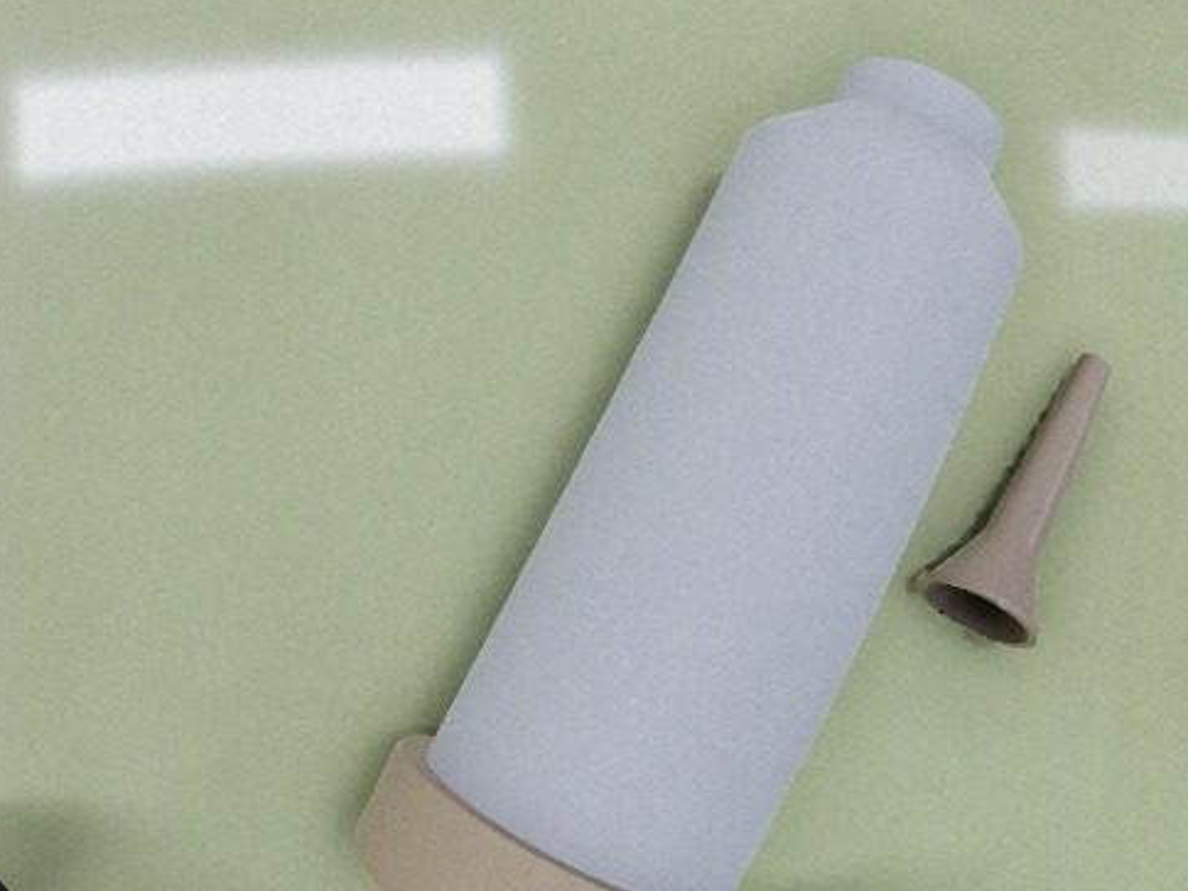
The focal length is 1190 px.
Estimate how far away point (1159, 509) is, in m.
0.206
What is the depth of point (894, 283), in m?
0.142
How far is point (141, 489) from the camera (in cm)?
17.1
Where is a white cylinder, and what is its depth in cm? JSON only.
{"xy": [533, 857], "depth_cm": 13.2}
